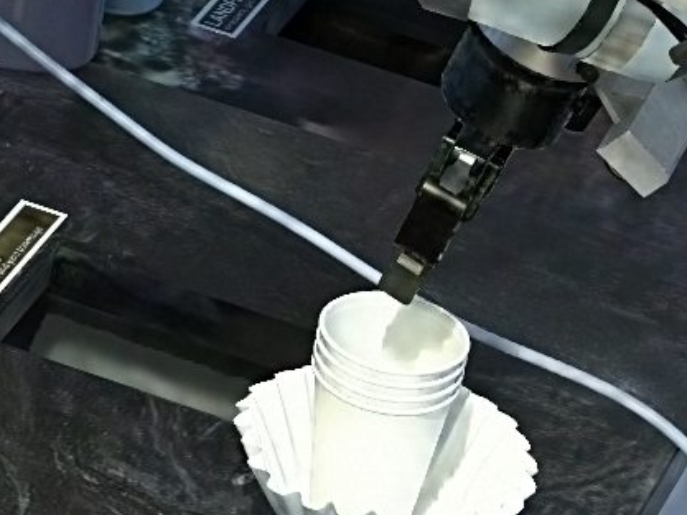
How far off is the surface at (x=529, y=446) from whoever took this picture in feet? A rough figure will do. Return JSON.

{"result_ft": 10}

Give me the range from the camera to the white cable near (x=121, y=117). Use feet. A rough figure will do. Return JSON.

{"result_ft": 11}

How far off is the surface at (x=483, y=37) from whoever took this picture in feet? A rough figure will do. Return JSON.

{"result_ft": 9}

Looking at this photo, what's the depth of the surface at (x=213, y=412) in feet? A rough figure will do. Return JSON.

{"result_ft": 11}

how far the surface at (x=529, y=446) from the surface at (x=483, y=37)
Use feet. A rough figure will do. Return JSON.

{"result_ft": 1}

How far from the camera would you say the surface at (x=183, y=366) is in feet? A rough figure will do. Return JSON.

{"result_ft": 11}

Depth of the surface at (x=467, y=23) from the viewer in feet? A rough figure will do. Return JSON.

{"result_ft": 12}

